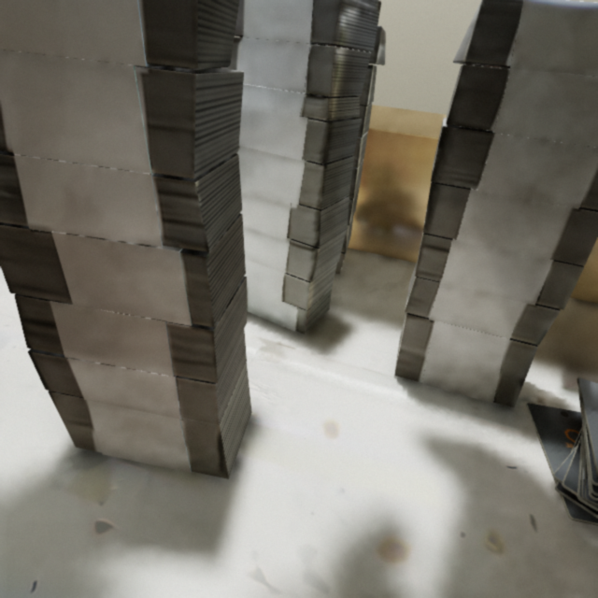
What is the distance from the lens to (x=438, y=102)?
119.2cm

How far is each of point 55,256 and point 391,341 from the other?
0.266 meters

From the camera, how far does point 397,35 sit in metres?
1.147

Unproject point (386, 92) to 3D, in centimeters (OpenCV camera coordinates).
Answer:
(27.3, -64.4, 122.6)

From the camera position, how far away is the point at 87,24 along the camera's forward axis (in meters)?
0.114

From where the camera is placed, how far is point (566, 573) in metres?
0.195

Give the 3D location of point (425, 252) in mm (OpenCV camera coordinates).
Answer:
(81, -29, 250)

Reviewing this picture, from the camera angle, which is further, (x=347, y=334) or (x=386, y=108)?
(x=386, y=108)

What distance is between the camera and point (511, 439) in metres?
0.264

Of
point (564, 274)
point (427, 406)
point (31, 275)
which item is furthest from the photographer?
point (427, 406)

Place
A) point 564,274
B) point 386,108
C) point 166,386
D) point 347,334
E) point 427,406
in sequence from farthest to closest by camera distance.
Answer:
point 386,108 → point 347,334 → point 427,406 → point 564,274 → point 166,386

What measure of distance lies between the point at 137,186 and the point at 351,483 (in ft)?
0.626

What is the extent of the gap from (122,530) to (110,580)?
22 millimetres

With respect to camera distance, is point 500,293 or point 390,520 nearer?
point 390,520

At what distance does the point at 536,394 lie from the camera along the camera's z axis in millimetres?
304

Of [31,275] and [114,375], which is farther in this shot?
[114,375]

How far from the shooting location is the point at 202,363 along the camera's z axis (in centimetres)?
17.4

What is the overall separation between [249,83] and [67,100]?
0.559ft

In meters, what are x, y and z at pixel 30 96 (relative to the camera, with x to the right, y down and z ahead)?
(-0.087, -0.065, 0.127)

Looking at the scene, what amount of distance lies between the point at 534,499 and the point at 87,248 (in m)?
0.268

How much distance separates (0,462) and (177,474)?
0.097 metres

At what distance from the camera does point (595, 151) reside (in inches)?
7.76

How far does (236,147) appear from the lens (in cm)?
16.9
